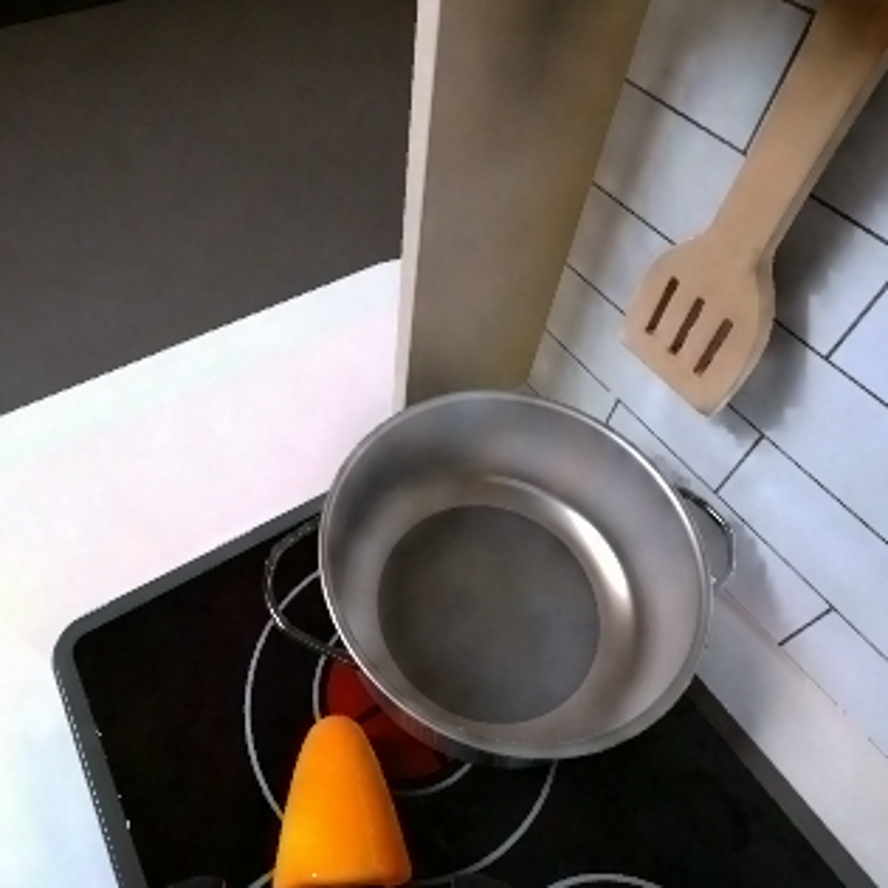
From the image, the width of the silver metal pot is estimated at 119 mm.
